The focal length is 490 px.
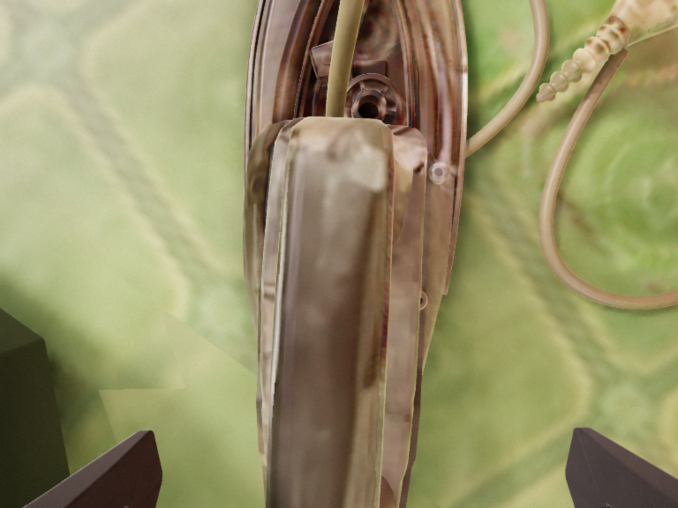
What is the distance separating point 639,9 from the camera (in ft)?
0.674

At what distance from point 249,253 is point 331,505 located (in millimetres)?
122

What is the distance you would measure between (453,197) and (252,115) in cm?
10.2

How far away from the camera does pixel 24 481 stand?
17.7 centimetres

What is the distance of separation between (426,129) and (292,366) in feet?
0.437

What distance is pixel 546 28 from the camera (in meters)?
0.227

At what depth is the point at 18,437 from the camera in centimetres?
17.7

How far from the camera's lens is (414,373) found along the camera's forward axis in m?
0.188

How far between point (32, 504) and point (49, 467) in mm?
141

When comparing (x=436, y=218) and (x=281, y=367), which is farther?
(x=436, y=218)

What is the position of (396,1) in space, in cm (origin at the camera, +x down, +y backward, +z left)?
(-10.8, -20.9, -2.5)

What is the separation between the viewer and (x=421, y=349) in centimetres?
20.5

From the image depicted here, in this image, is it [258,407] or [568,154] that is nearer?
[258,407]

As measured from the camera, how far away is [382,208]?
0.120 metres

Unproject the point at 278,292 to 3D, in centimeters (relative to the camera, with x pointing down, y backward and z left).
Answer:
(0.9, -12.0, 1.5)

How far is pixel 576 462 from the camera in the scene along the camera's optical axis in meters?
0.102

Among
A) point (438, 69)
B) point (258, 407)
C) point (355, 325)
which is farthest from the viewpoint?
point (438, 69)
